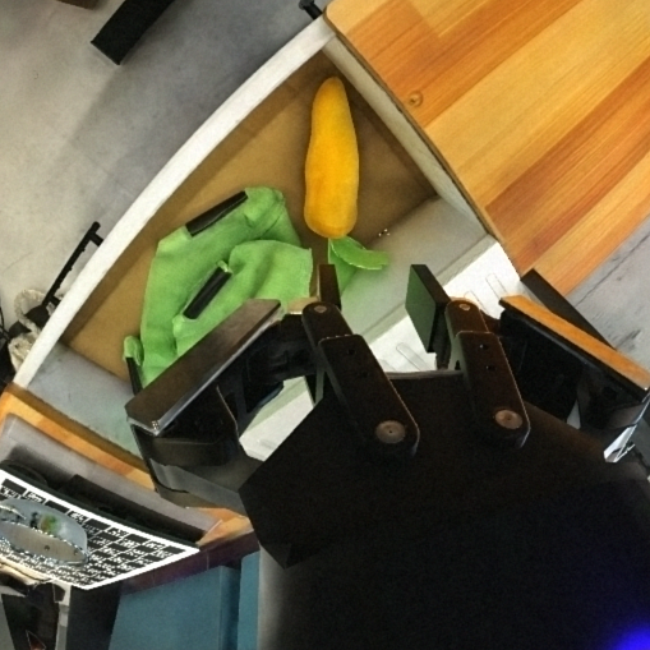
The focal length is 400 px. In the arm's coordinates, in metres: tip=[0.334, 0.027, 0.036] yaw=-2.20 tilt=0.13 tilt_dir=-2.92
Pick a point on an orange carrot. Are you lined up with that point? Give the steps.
Orange carrot: at (322, 207)
Where the gripper would land: (334, 208)
Offset right in the picture ≈ -0.006 m
Offset up in the picture ≈ 0.000 m
Picture right, in the arm's axes = (cos(yaw), sin(yaw)) = (cos(-2.20), sin(-2.20)) = (-0.589, -0.808)
Picture up, in the arm's axes = (-sin(yaw), cos(yaw)) = (0.808, -0.589)
Move = offset right · picture right + offset up · picture up = -0.006 · (-0.589, -0.808) + 0.000 · (0.808, -0.589) = (0.004, 0.005) m
Target = tip + move = (0.334, 0.027) + (0.004, 0.005) = (0.338, 0.032) m
Length of the move = √(0.004² + 0.005²) = 0.006 m
Lined up (within 0.02 m)? 0.006 < 0.02, so yes
